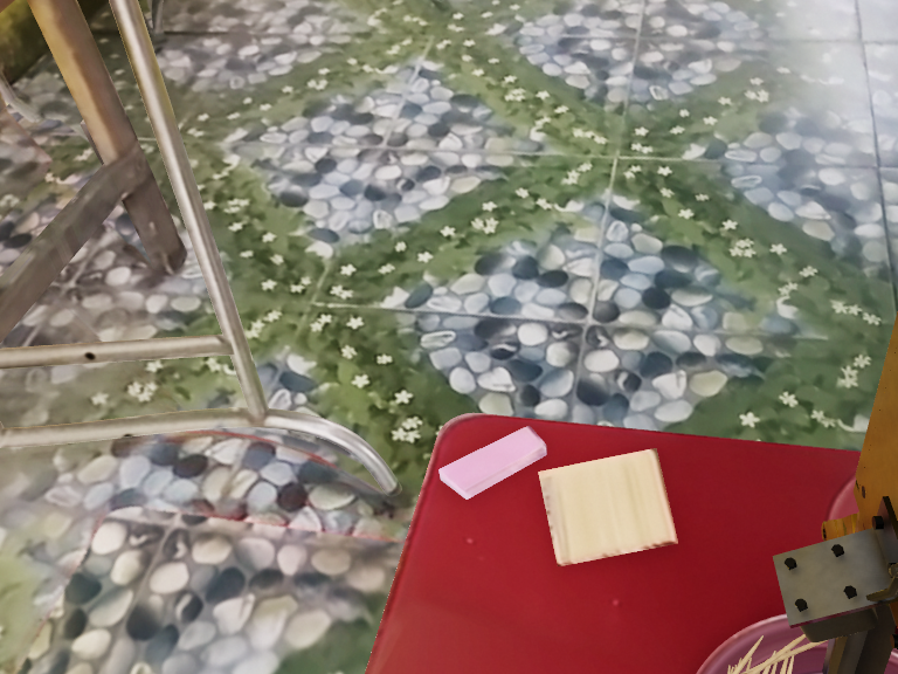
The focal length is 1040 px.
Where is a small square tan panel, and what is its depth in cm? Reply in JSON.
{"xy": [584, 523], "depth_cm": 55.5}
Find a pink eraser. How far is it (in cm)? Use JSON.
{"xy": [471, 472], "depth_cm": 58.3}
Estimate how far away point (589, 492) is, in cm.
56.9
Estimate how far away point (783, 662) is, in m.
0.486
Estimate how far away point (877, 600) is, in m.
0.328
